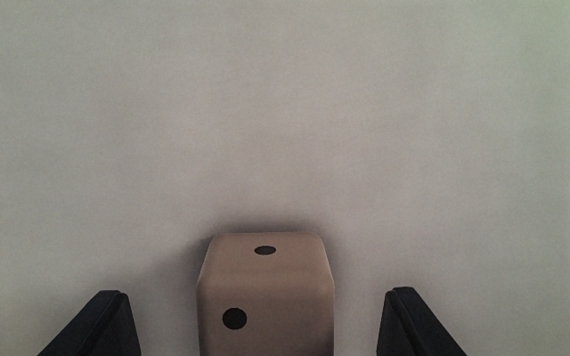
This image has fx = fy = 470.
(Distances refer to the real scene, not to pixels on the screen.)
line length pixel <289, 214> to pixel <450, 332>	2.3 inches
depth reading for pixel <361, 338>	5.3 inches
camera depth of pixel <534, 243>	5.0 inches
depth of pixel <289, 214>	4.9 inches
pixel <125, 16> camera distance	4.3 inches
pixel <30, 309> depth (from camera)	5.1 inches
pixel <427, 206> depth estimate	4.9 inches
